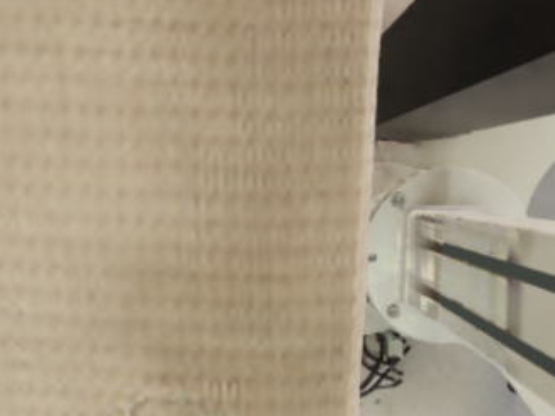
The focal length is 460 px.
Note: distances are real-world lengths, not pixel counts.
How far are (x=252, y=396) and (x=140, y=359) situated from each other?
0.054 meters

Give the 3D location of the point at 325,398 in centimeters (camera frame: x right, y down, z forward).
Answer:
(2.1, 8.7, 20.5)

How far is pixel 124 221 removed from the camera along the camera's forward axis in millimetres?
193

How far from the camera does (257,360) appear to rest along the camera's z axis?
0.660ft

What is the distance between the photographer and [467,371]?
0.930 meters

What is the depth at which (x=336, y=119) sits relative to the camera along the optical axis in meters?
0.198

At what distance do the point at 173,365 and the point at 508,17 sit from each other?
0.361 m

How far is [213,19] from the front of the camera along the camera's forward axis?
19.2 cm

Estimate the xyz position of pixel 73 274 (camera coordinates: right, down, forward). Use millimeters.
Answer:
(-90, 29, 192)

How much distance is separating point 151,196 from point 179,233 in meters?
0.020

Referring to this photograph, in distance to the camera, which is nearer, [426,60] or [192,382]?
[192,382]

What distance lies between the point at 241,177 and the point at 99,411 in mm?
125

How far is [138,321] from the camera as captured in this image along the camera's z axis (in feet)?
0.643

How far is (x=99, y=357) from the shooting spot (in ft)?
0.641

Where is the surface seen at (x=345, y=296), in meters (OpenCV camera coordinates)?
(0.029, 0.040, 0.203)

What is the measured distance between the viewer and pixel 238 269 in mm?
198

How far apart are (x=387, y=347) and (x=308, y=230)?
75.9 centimetres

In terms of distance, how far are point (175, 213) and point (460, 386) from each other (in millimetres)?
916

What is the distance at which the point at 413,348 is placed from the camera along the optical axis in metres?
0.918
